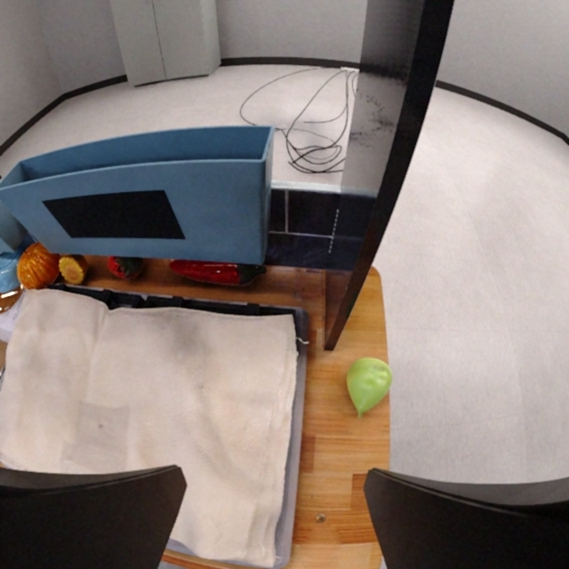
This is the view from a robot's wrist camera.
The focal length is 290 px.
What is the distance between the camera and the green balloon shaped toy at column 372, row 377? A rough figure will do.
19 cm
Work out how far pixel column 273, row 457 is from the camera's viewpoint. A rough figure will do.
17 cm
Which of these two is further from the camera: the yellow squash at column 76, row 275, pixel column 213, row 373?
The yellow squash at column 76, row 275
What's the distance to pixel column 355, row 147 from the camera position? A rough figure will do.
15 cm
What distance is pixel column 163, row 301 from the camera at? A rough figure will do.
24 cm
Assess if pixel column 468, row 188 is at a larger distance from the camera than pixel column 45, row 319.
Yes
